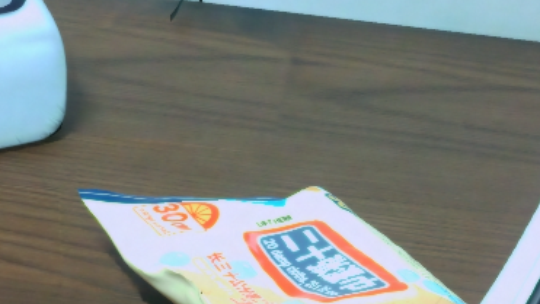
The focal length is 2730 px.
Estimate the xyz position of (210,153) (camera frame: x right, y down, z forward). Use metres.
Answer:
(-0.030, 0.001, 1.357)

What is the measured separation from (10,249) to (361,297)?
199 mm

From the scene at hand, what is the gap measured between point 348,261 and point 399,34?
359 millimetres

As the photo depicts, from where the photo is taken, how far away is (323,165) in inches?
53.13

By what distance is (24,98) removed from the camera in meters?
1.343

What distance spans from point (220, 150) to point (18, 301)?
0.617 feet

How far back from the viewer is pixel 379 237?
1.196 m

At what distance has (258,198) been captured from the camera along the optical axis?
126.6cm

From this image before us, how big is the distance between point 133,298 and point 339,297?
0.122 metres

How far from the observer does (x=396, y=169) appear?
4.423 feet

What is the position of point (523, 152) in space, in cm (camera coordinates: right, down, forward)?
(12.7, 0.0, 137.3)

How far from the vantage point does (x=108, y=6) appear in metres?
1.529

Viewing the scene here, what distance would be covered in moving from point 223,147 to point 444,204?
0.398 ft

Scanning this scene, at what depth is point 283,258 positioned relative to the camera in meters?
1.182

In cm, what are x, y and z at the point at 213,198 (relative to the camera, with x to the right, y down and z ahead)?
(-2.6, 2.1, 125.7)

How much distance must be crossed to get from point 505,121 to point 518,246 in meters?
0.643

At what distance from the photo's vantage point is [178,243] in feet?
3.887

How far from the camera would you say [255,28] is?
59.39 inches
